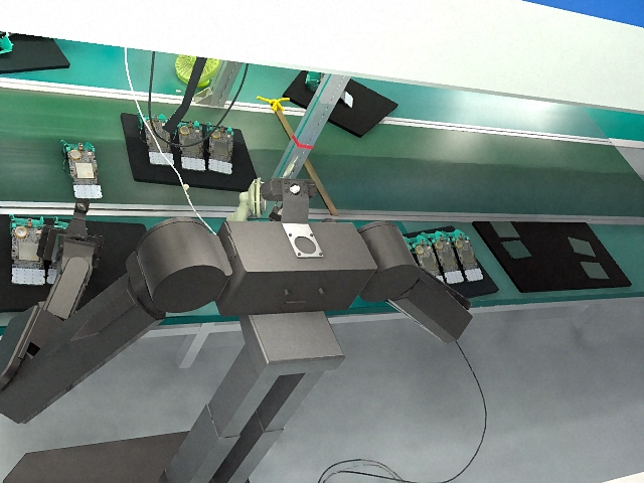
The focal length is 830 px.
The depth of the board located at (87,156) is 2.02 meters.
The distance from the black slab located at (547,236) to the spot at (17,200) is 1.68 meters.
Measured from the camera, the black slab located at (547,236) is 2.73 meters away.
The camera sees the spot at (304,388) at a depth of 1.48 meters.
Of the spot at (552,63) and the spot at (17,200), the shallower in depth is the spot at (17,200).
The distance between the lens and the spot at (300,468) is 2.57 meters.
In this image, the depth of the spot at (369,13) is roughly 2.09 meters.
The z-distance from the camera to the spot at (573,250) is 2.75 meters.
